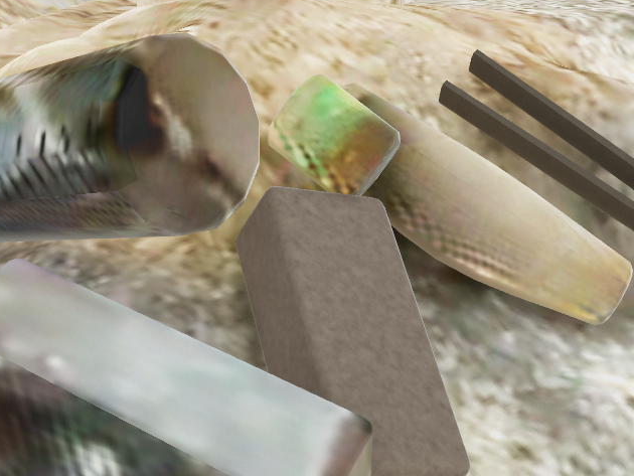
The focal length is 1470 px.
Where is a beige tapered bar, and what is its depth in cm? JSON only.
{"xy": [451, 212], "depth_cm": 46.8}
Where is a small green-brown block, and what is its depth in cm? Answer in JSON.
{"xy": [312, 135], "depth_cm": 45.2}
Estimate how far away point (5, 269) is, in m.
0.36
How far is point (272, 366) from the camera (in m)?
0.43
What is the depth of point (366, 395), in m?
0.40
